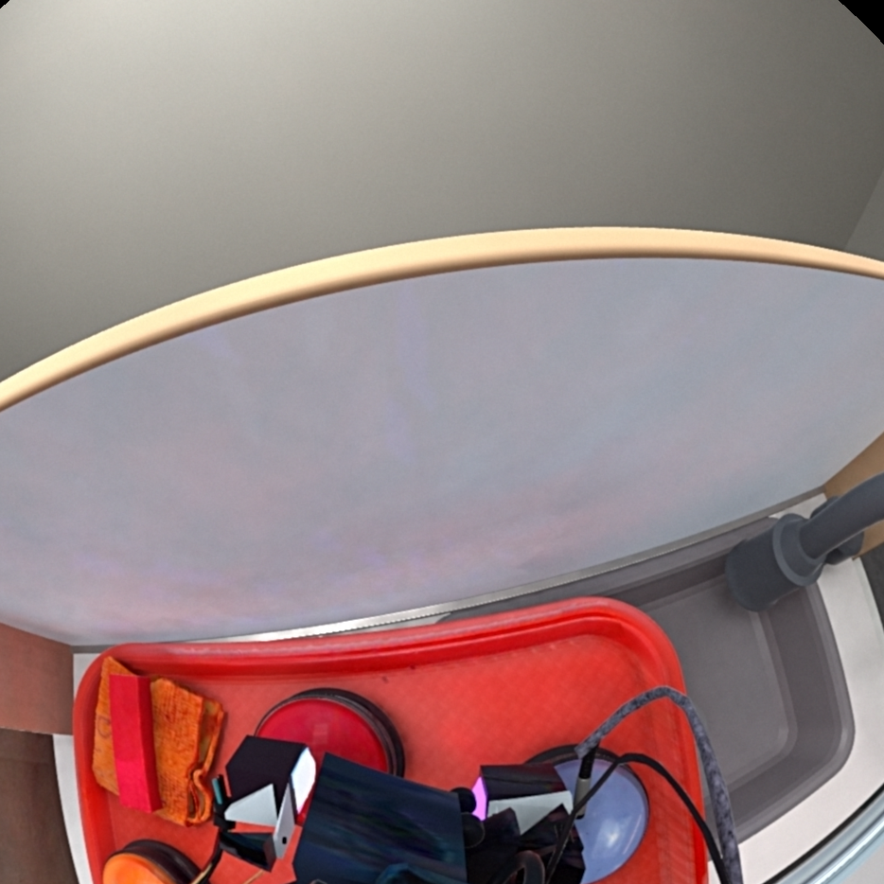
Measured against the claw, the orange folded cloth at (189, 714) lies left.
To be level with point (445, 753), the gripper must still advance 59 mm.
Lining the jaws up with the red block requires a translation of 148 mm to the left and 44 mm down.
Compared with the fingertips, point (528, 729) sits off to the side by 67 mm to the right.
The planar move that aligns the end effector with point (724, 756) is 245 mm to the right and 89 mm down.
Along the tool axis, the red block sits beyond the tool tip by 32 mm.
